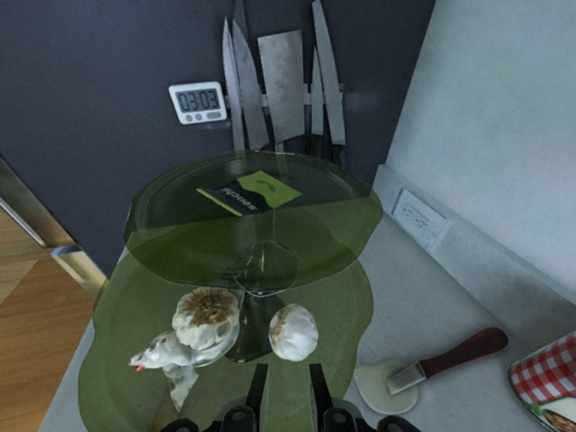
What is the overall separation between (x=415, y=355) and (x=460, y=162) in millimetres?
329

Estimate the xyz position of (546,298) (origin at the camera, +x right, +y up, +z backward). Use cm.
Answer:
(34.0, -10.9, -27.7)

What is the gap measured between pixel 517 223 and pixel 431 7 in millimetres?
401

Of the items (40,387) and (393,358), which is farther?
(40,387)

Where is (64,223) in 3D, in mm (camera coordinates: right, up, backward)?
(-471, -15, -444)

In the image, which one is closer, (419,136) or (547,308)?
(547,308)

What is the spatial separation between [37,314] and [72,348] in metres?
0.40

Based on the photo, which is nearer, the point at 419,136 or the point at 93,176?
the point at 93,176

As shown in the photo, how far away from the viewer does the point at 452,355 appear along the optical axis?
0.951ft

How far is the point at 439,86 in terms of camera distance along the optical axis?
0.39 meters

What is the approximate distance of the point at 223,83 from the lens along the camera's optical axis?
1.209 feet

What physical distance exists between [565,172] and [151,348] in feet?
1.55

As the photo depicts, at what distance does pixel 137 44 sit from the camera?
31.3cm

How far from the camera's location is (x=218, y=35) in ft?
1.08

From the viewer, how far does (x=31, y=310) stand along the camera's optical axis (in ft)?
4.18

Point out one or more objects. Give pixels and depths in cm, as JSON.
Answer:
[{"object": "glass stand", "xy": [310, 229], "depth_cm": 16.2}, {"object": "digital timer", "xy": [194, 110], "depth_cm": 36.3}, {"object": "small garlic bulb", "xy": [292, 319], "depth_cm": 18.0}, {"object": "knife", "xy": [329, 82], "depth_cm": 40.4}, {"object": "large garlic bulb", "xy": [208, 316], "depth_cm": 16.4}, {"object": "kitchen utensil", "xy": [383, 378], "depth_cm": 27.4}]

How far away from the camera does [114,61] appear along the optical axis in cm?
31.8

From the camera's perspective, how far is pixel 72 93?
1.073ft
